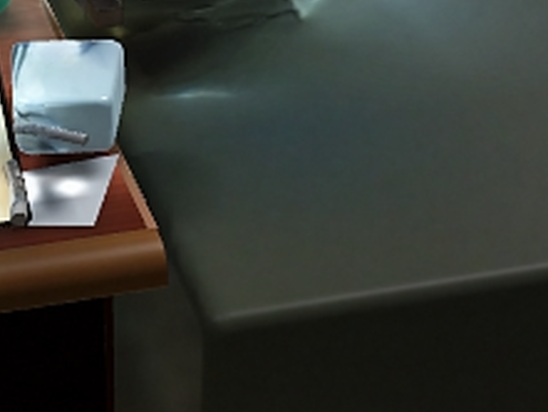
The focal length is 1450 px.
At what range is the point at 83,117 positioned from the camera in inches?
34.70

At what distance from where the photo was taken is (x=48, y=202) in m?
0.851

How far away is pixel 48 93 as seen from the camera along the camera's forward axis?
0.880m

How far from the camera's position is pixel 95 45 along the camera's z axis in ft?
3.064

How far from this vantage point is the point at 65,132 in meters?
0.866

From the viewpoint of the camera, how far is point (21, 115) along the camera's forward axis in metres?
0.876

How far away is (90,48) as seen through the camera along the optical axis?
3.054 feet
